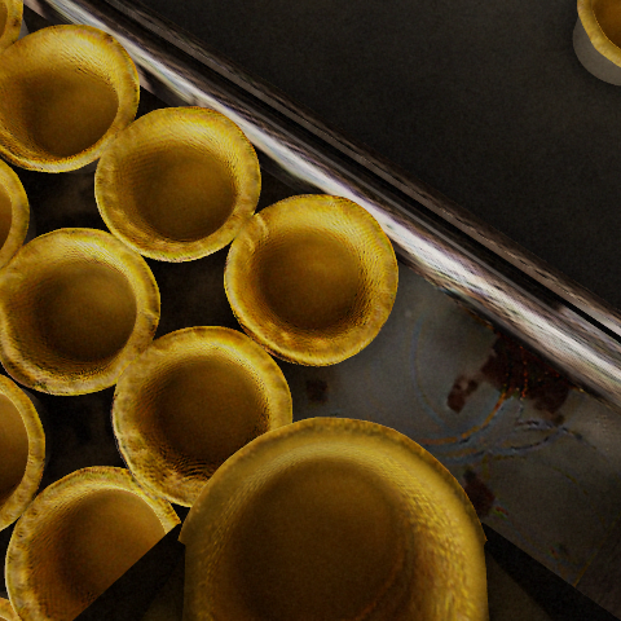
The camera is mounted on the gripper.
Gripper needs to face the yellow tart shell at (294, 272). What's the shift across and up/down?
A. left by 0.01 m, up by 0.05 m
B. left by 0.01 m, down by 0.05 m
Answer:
A
